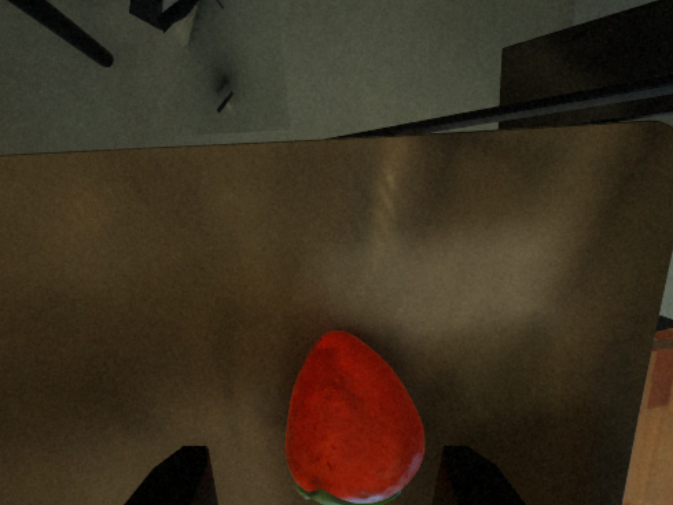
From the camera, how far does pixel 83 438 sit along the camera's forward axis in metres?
0.104

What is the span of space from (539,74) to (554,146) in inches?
1.28

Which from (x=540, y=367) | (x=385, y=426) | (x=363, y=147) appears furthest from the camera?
(x=540, y=367)

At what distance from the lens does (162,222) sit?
9.7 cm

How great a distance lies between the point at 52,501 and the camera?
10.6 centimetres

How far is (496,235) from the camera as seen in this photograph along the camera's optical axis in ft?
0.381

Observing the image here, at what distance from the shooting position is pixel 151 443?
108 mm

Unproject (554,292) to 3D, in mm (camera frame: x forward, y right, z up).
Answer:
(124, 76, -15)

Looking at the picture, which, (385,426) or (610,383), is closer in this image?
(385,426)

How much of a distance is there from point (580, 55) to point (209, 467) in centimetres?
16.2

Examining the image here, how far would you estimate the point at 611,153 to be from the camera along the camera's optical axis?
4.64 inches

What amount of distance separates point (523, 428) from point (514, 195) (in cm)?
9.0

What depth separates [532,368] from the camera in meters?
0.129

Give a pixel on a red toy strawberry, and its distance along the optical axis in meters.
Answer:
(367, 448), 0.080 meters

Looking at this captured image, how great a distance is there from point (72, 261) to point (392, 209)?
3.62 inches

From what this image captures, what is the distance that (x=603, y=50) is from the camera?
116mm

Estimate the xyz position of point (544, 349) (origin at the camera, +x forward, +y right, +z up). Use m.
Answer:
(0.128, 0.076, -0.036)

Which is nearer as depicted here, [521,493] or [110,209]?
[110,209]
